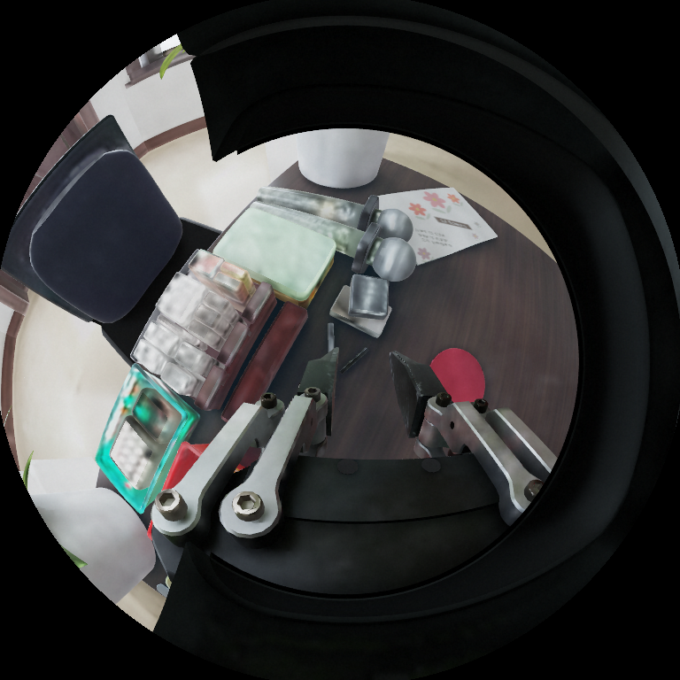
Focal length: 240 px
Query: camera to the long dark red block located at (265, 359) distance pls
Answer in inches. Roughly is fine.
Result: Around 9 in.
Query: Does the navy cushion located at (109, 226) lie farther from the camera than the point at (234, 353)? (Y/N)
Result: Y
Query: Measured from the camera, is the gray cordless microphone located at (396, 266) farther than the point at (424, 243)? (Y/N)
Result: N
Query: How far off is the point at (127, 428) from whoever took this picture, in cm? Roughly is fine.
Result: I'd say 18 cm.
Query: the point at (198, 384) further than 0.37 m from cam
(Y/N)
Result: N
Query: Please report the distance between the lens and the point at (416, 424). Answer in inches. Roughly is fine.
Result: Estimated at 3 in.
